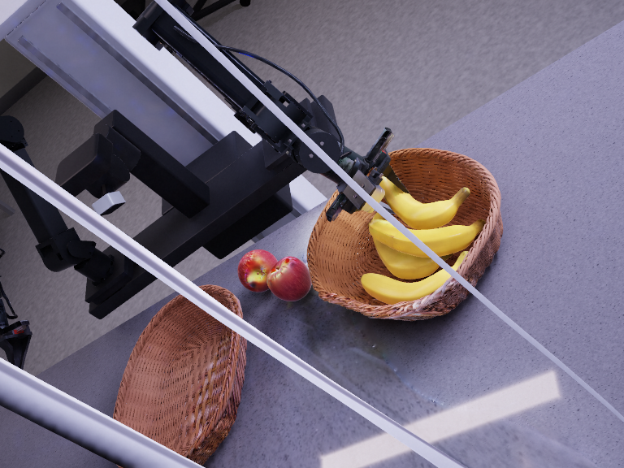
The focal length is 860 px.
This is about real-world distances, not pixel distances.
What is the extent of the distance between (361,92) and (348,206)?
198.8 centimetres

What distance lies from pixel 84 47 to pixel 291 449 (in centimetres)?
90.3

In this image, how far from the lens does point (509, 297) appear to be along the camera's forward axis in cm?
121.6

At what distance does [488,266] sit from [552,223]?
0.366 ft

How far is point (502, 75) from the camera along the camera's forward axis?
2796mm

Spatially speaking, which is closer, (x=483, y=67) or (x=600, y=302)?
(x=600, y=302)

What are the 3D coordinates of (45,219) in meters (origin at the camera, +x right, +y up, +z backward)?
(-0.529, 0.028, -1.722)

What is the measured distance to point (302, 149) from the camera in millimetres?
1243

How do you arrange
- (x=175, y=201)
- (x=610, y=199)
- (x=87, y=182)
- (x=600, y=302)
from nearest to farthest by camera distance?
(x=600, y=302), (x=610, y=199), (x=87, y=182), (x=175, y=201)

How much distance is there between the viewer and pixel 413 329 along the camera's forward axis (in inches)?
51.12

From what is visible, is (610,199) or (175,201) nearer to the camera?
(610,199)

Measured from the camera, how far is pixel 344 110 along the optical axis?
327.7 cm

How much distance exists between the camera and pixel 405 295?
1283mm

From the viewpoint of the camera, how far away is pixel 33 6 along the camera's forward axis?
163.4 centimetres

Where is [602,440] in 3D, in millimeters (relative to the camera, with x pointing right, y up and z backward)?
(341, -243, -1008)

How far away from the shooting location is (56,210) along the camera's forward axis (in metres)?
1.748

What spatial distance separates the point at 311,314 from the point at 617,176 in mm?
547

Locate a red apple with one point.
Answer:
(296, 277)
